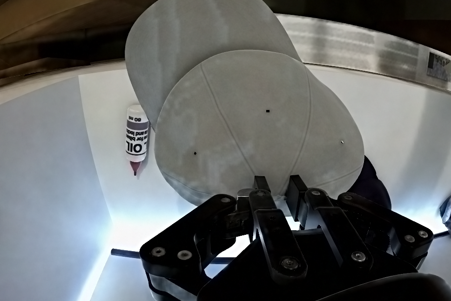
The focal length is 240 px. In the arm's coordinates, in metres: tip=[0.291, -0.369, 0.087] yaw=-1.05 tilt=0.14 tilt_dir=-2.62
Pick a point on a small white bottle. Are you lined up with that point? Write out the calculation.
Small white bottle: at (137, 148)
Going straight down, the gripper lands at: (264, 149)
Error right in the picture ≈ -0.199 m
Error up in the picture ≈ -0.083 m
Picture right, in the arm's axes = (cos(yaw), sin(yaw)) = (cos(-1.05), sin(-1.05)) = (0.498, -0.867)
Picture up, in the arm's axes = (-sin(yaw), cos(yaw)) = (0.867, 0.498)
Move = error right · picture right + error up · picture up = -0.199 · (0.498, -0.867) + (-0.083) · (0.867, 0.498) = (-0.171, 0.131) m
Goal = tip + move = (0.291, -0.369) + (-0.171, 0.131) = (0.120, -0.238) m
Distance to move = √((-0.171)² + 0.131²) = 0.215 m
Lined up (within 0.02 m)? 0.215 ≥ 0.02, so no
